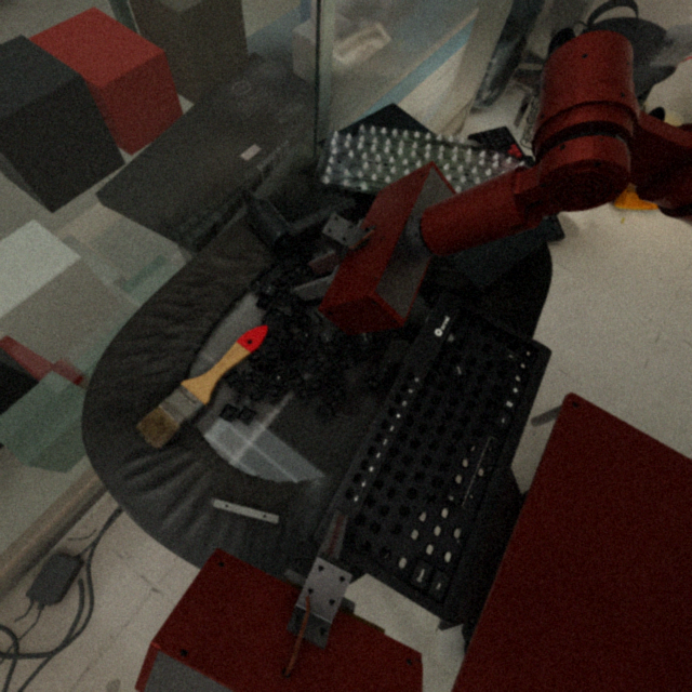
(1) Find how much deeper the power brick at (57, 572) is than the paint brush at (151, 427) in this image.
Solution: 12 inches farther.
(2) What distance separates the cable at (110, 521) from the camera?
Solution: The cable at (110, 521) sits about 31 inches away.
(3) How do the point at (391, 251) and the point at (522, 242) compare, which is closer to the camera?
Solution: Should be the point at (391, 251).
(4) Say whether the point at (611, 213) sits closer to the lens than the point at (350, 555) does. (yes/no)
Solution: no
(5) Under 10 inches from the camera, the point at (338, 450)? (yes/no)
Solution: no
